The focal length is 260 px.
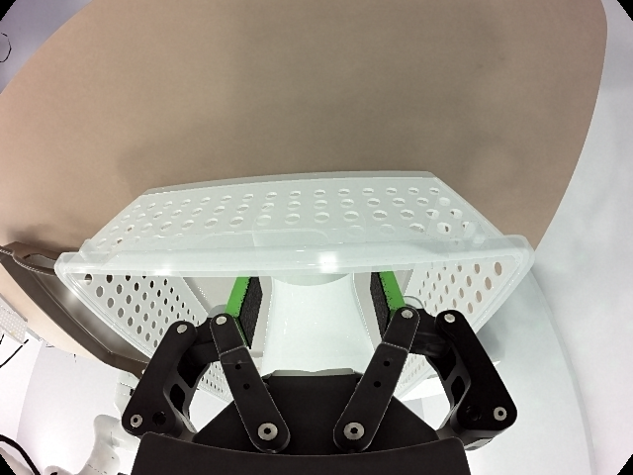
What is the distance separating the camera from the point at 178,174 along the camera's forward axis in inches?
5.42

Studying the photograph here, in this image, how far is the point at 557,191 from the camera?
143 mm

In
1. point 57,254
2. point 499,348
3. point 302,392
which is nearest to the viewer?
point 302,392

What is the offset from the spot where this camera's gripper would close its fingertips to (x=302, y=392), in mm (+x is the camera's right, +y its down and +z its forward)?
(-4, 32, -77)

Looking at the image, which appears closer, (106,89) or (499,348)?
(106,89)

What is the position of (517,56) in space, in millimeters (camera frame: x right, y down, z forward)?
(104, -93, 85)

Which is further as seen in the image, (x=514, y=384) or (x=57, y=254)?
(x=514, y=384)

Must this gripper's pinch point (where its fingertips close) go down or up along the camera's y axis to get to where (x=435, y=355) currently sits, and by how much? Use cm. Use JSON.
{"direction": "down", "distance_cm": 3.4}

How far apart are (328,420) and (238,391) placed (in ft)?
0.101

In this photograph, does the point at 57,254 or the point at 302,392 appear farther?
the point at 57,254

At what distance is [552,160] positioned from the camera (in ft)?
0.413

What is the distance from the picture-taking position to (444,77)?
3.95 inches

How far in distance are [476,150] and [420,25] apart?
0.254ft

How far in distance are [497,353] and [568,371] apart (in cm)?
54.3

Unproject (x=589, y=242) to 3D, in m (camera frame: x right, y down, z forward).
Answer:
(0.866, 0.017, 0.513)

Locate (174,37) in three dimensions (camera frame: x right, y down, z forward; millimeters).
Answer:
(-65, -91, 84)

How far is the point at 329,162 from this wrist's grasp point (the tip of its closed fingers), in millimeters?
65

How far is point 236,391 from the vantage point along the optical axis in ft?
0.244

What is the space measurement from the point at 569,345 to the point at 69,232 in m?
1.276

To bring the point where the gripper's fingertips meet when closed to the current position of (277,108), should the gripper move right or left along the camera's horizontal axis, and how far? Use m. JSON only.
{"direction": "left", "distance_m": 0.018}

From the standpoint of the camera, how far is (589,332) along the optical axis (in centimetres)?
48.8

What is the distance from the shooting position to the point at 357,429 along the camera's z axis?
0.061 metres

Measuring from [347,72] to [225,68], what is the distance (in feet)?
0.183

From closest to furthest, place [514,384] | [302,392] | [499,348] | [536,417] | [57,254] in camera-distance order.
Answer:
1. [302,392]
2. [57,254]
3. [536,417]
4. [514,384]
5. [499,348]

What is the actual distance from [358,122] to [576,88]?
14.9 cm

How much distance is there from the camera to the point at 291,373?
0.290 ft

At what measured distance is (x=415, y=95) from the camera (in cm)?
10.8
